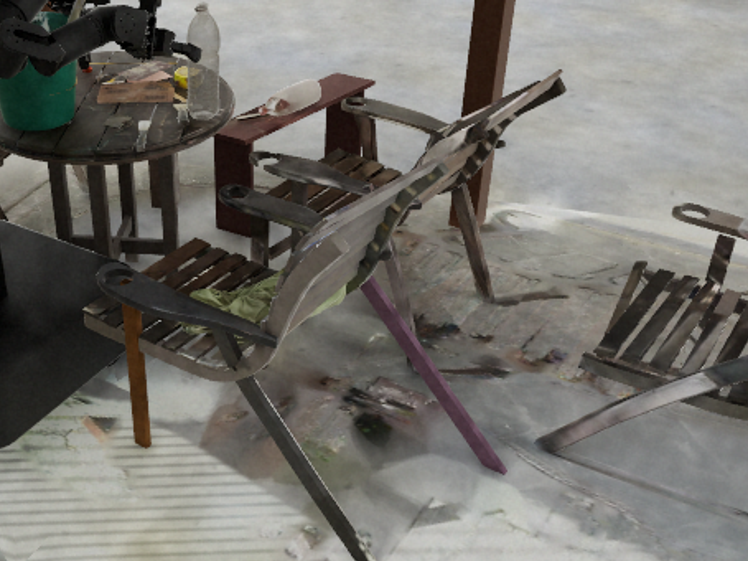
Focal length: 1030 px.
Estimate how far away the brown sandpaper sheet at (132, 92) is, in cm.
302.1
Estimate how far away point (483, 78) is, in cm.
330.9
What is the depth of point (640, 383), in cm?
242.2
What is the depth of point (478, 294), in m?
3.25
